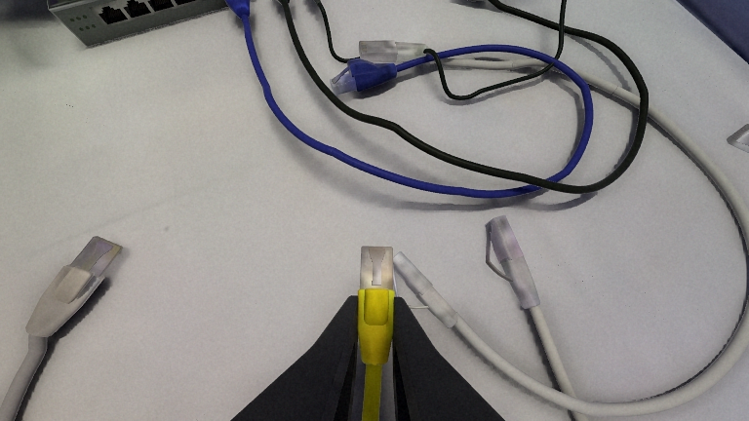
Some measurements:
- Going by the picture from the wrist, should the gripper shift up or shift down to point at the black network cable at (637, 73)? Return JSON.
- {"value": "up"}
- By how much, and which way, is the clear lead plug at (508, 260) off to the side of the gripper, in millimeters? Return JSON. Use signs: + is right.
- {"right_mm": 62}
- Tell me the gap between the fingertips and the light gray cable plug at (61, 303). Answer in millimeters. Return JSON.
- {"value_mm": 137}
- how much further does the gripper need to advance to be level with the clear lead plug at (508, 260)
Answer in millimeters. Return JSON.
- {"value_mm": 38}
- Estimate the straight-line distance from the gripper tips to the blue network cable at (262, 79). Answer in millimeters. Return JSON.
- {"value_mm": 137}
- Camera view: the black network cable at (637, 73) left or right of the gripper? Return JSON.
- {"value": "right"}
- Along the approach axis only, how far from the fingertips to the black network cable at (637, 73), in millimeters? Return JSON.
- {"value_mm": 124}
